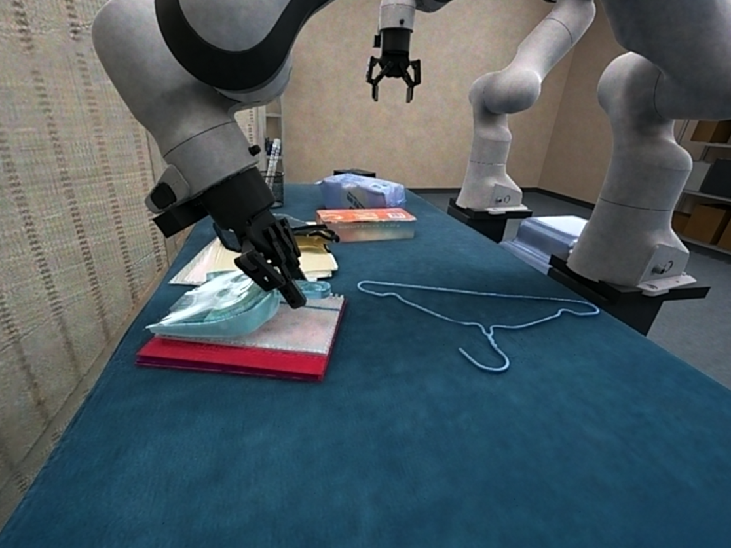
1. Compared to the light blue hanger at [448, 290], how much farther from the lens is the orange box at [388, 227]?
21.2 centimetres.
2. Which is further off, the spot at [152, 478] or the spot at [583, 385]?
The spot at [583, 385] is further away.
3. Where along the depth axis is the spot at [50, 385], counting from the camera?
It's roughly 63.7 centimetres from the lens.
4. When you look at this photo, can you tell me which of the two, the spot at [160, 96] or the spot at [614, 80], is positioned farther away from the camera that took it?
The spot at [614, 80] is further.
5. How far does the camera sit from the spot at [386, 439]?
Roughly 32.0 centimetres from the viewpoint.
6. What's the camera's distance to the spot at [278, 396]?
I'd estimate 35.7 centimetres.
